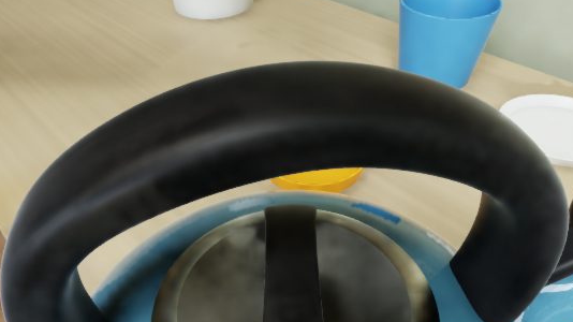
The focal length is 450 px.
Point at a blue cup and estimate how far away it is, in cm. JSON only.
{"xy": [467, 16], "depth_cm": 45.8}
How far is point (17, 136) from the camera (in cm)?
42.6
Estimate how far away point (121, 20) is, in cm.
61.3
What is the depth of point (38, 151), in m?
0.408
